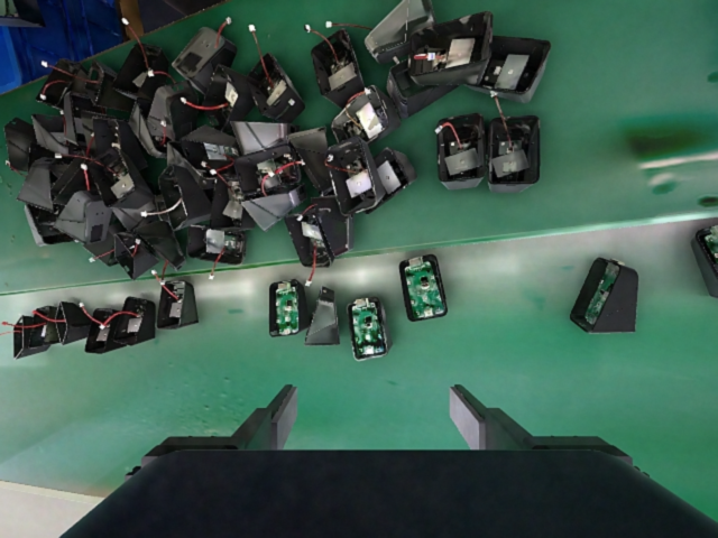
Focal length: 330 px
Query: How much further from the camera does the point at x=160, y=46 appear to be than the housing at pixel x=331, y=59? Roughly is fine.
Result: 0.06m
Query: How much further from the camera does the point at x=70, y=503 appear to be than the point at x=628, y=296? Roughly is fine.
Result: 0.39m
Query: How much further from the camera does the point at x=398, y=350 appear to be than the point at x=518, y=6? Roughly is fine.
Result: 0.10m
Query: Need depth of the point at x=357, y=345 from the camera. Roughly is fine.
Result: 0.37m
Query: Quick one: depth of the point at x=643, y=342? Roughly is fine.
Result: 0.32m
Query: distance the housing at pixel x=331, y=59 and the point at x=70, y=503
Roughly is fine.
Result: 0.94m
